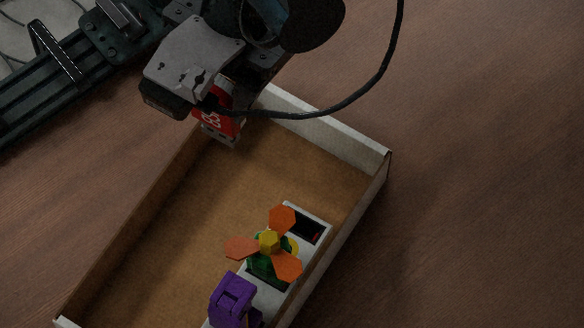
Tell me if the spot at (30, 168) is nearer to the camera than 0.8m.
No

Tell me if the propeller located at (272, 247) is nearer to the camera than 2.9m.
Yes

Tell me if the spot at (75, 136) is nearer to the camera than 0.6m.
No

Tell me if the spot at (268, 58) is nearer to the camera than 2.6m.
Yes

